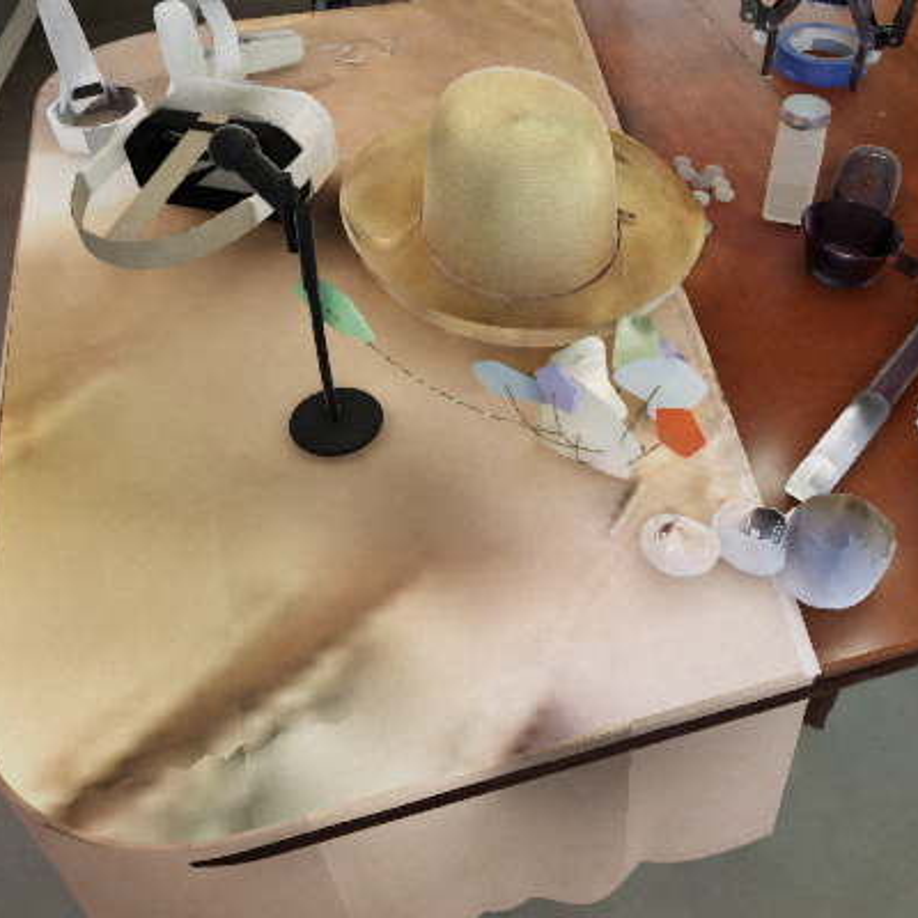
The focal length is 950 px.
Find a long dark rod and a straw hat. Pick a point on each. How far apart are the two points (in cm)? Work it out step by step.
Long dark rod: pixel (909, 361), depth: about 73.4 cm
Straw hat: pixel (496, 246), depth: about 75.6 cm
Offset in the image plane: about 33.5 cm
Depth offset = 75.6 - 73.4 = 2.2 cm
Distance = sqrt(offset in the image plane^2 + depth offset^2) = sqrt(33.5^2 + 2.2^2) = 33.6 cm
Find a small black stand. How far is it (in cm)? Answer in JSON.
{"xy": [333, 428], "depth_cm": 69.8}
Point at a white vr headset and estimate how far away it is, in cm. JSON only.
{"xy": [166, 145], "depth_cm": 88.0}
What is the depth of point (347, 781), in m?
0.529
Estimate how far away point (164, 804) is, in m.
0.518
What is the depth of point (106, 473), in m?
0.675
